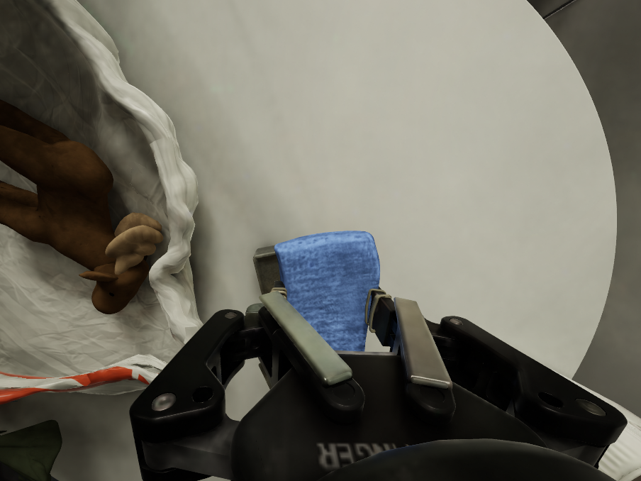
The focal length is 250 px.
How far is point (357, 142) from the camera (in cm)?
26.0
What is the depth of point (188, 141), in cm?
25.7
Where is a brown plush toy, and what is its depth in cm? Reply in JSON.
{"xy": [90, 234], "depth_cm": 24.6}
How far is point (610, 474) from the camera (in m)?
0.207
